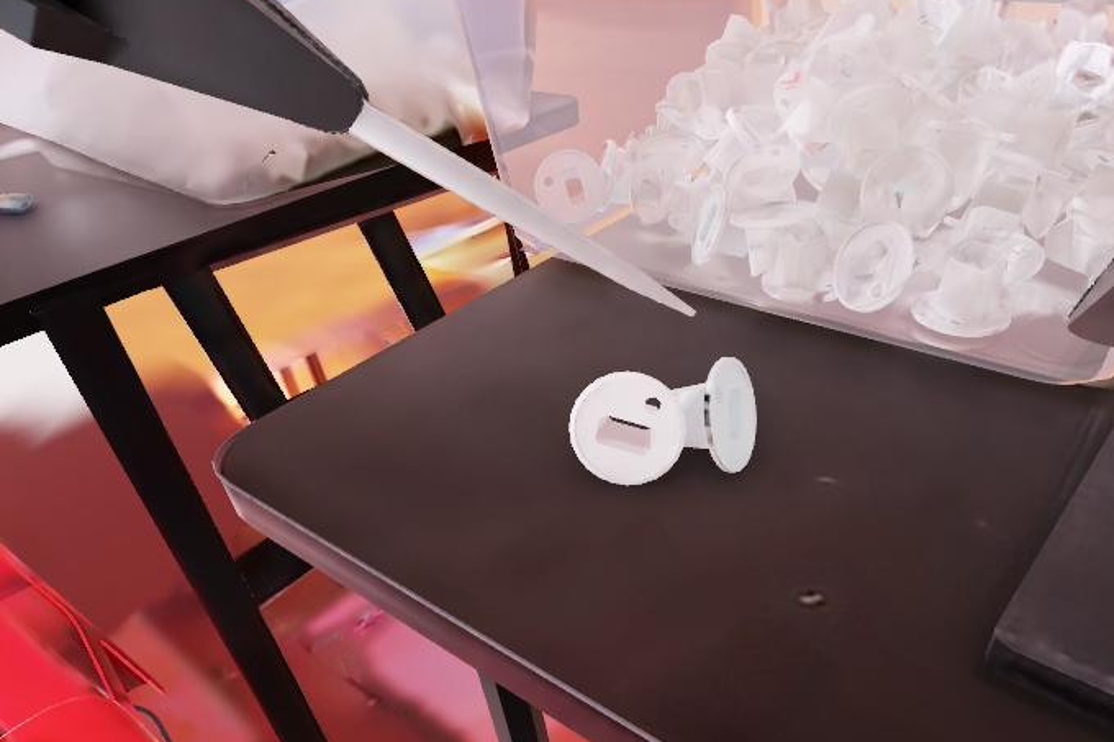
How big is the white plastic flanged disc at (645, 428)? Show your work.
True size ≈ 3.3 cm
Edge pixels: (570, 428), (686, 428)
Apparent size = 686 − 570 = 116 px
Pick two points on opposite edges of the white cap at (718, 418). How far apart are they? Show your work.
True size ≈ 2.9 cm
Edge pixels: (708, 375), (730, 471)
Apparent size = √((730 − 708)² + (471 − 375)²) = 98 px
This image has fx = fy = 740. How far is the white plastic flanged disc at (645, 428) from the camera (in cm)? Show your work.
Depth = focal length × true size / apparent size = 740 × 3.3 / 116 = 21.1 cm
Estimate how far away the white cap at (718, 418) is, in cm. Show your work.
Depth = focal length × true size / apparent size = 740 × 2.9 / 98 = 21.9 cm
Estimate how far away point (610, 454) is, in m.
0.216
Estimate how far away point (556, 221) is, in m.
0.105
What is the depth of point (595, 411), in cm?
21.2
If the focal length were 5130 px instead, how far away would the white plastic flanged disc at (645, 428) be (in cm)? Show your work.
Depth = focal length × true size / apparent size = 5130 × 3.3 / 116 = 145.9 cm
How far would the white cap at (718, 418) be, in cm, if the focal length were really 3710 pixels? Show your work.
Depth = focal length × true size / apparent size = 3710 × 2.9 / 98 = 109.8 cm
